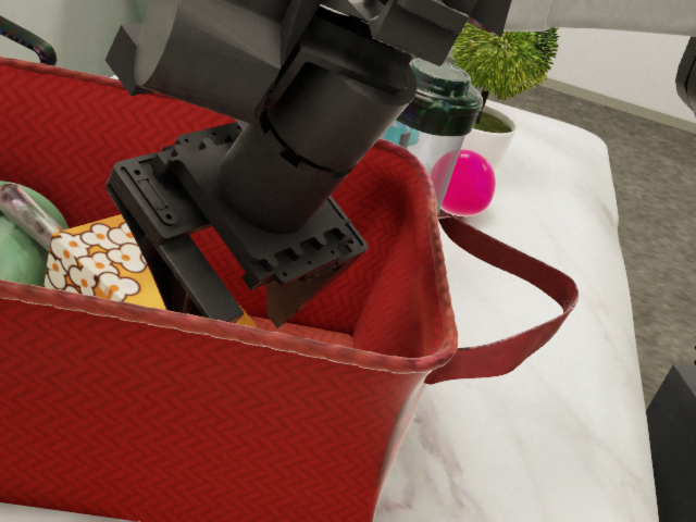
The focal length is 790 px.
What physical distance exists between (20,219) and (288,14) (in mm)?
283

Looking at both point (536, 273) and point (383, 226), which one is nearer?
point (536, 273)

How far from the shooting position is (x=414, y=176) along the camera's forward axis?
22.32 inches

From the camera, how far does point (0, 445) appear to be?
1.400 ft

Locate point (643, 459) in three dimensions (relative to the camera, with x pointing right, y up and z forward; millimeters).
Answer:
(236, -159, 634)

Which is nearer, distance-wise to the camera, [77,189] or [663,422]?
[77,189]

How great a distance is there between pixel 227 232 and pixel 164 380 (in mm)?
81

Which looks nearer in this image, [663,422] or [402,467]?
[402,467]

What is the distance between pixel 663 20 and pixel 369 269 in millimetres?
306

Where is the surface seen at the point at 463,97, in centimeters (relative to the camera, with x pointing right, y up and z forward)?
(9.1, 12.8, 62.1)

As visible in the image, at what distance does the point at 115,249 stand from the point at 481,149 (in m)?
0.511

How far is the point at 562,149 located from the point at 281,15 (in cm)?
89.6

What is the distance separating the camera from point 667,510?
726 millimetres

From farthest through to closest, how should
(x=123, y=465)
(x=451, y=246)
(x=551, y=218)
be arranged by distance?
(x=551, y=218) → (x=451, y=246) → (x=123, y=465)

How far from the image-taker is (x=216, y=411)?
409 mm

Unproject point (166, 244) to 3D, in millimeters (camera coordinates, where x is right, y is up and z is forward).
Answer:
(-93, 9, 408)

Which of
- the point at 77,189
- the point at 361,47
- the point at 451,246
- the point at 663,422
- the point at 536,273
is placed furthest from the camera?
the point at 451,246

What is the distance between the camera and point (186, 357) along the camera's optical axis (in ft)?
1.241

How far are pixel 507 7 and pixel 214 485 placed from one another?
0.970ft

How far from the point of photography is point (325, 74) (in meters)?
0.348

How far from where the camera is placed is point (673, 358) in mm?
2127

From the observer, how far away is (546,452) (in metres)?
0.596

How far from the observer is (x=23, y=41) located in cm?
129.6
